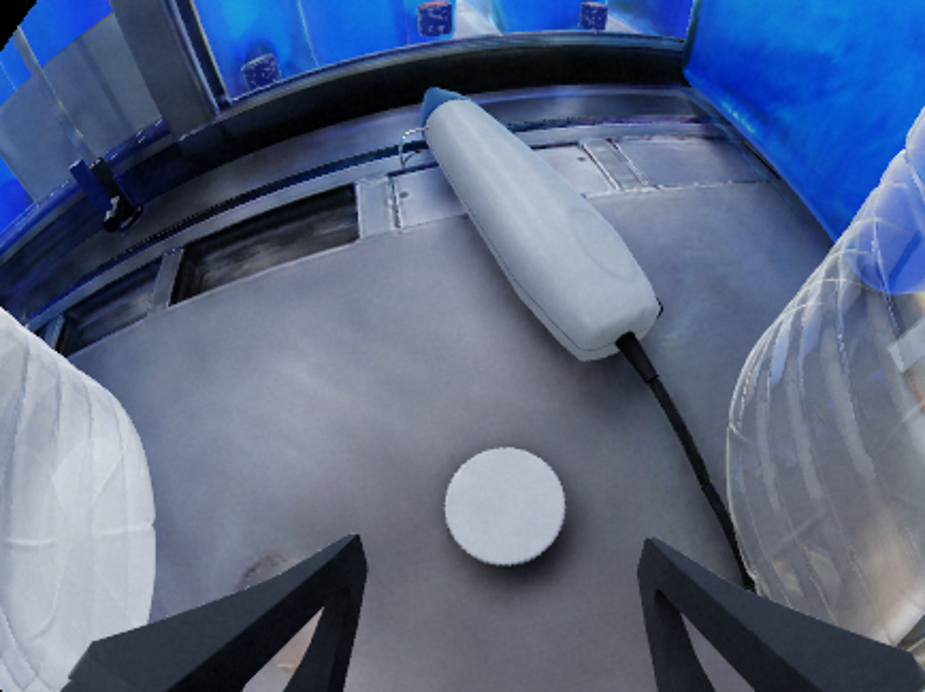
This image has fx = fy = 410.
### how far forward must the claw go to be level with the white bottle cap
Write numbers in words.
Forty-five millimetres

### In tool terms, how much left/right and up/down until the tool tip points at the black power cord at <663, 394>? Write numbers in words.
Right: sixty-four millimetres and up: twenty millimetres

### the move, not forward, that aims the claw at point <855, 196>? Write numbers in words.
Right: two hundred thirty millimetres and up: one hundred twenty-nine millimetres

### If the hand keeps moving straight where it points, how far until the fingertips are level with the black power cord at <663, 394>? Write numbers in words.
Sixty-six millimetres

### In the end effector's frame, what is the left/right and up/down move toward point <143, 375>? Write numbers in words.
Left: two hundred twenty-seven millimetres and up: sixteen millimetres

